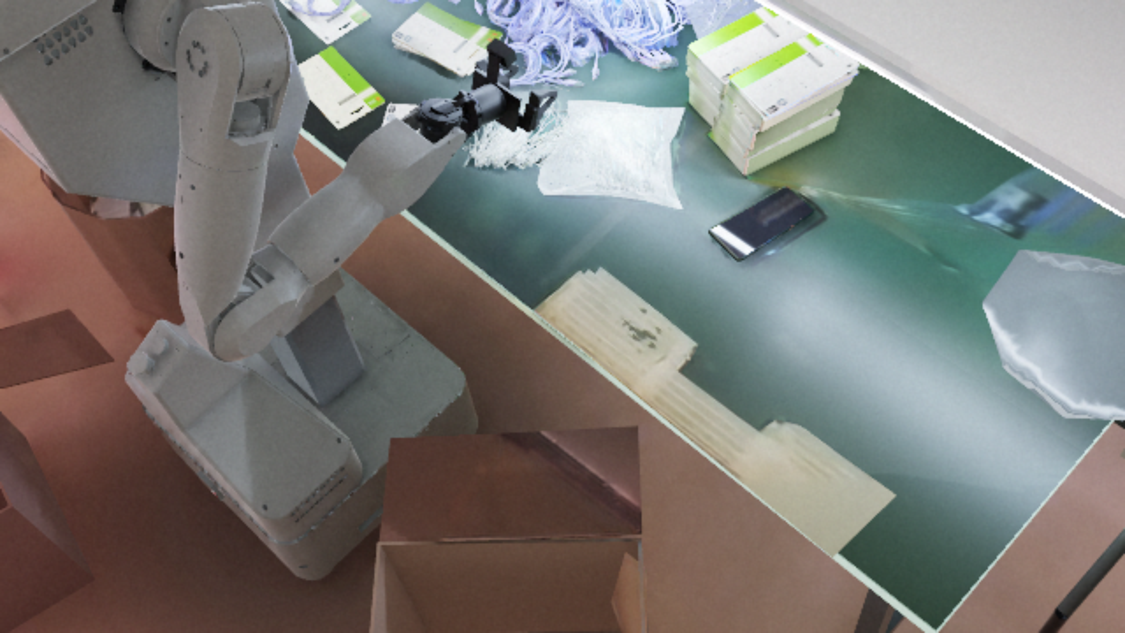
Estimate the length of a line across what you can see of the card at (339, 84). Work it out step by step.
Real size ≈ 10.4 cm
Edges: (316, 107), (356, 70)
Apparent size = √((356 - 316)² + (107 - 70)²) = 54 px
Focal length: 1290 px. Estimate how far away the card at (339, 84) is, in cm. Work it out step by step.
Distance from the camera = focal length · real size / apparent size = 1290 · 10.4 / 54 = 248.4 cm
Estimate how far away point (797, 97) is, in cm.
204.7
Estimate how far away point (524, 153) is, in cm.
223.9
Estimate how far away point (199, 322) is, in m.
1.817
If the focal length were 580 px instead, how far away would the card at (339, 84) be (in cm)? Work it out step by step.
Distance from the camera = focal length · real size / apparent size = 580 · 10.4 / 54 = 111.7 cm
